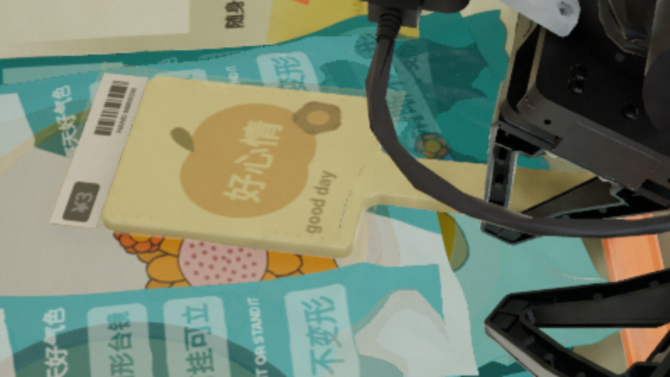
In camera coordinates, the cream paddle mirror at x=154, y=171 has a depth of 1.053 m.
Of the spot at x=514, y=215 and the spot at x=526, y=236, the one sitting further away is the spot at x=526, y=236.
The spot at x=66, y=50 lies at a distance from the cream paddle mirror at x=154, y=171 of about 0.097 m.
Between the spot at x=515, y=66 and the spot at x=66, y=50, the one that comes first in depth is the spot at x=515, y=66.
